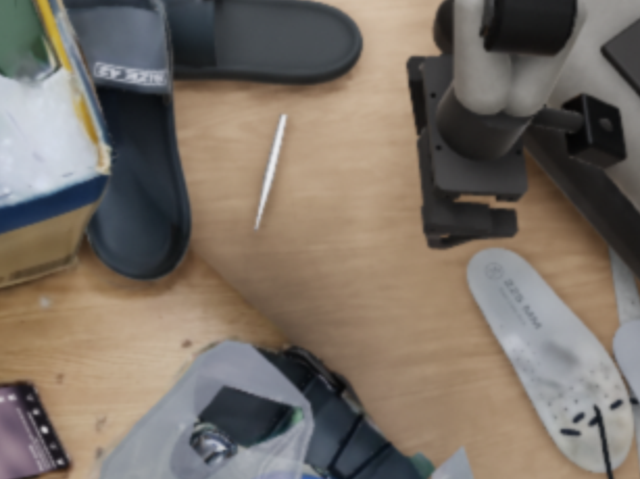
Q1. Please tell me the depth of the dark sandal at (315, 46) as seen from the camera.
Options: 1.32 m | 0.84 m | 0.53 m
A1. 1.32 m

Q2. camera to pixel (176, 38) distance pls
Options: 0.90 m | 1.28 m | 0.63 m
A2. 1.28 m

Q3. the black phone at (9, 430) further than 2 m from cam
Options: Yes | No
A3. No

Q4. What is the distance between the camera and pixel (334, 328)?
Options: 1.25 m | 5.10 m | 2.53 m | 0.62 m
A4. 1.25 m

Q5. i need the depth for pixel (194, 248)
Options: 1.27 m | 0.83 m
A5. 1.27 m

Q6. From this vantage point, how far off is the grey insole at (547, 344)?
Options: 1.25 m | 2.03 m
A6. 1.25 m

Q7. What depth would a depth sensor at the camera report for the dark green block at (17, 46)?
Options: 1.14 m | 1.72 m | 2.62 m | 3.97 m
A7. 1.14 m

